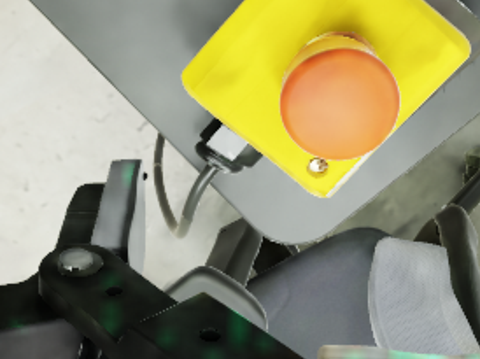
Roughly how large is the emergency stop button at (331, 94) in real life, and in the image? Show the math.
Real span ≈ 4.2 cm
Opposite edges: (294, 57), (380, 143)
Apparent span = √((380 − 294)² + (143 − 57)²) = 122 px
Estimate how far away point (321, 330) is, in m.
0.830
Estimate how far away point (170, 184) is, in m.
1.217
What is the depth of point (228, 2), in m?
0.319
